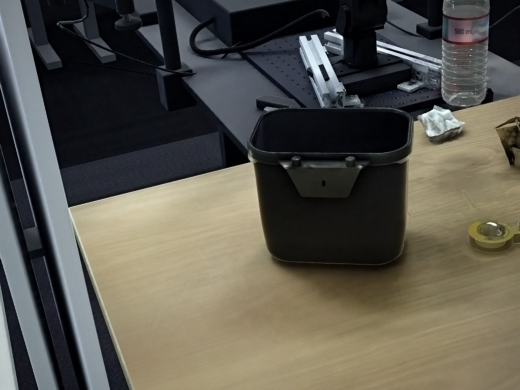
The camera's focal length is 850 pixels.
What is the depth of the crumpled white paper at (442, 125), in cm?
138.4
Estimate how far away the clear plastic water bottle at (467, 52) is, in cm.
119.0
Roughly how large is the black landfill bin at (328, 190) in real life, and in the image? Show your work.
Physical span ≈ 19.4 cm
Edges: (330, 107), (330, 263)
Span in pixels = 263 − 107 = 156 px
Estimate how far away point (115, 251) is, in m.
1.129
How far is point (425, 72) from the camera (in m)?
1.571
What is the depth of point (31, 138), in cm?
49.7
